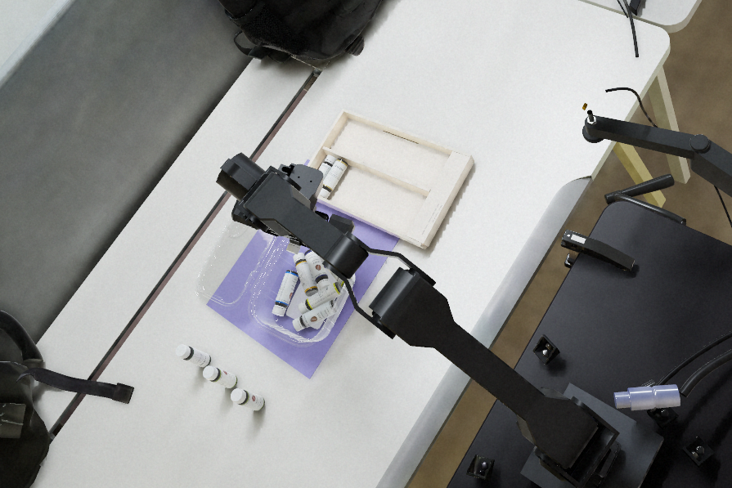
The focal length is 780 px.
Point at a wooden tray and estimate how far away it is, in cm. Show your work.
Pixel: (417, 172)
Edge pixels: (364, 222), (405, 130)
Size in the image = √((405 − 364)² + (222 − 130)²) = 101 px
Physical size ≈ 18.5 cm
Depth = focal length × physical size / size in the image = 780 × 18.5 / 101 = 142.9 cm
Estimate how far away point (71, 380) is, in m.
1.428
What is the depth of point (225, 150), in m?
1.564
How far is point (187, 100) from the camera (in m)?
1.579
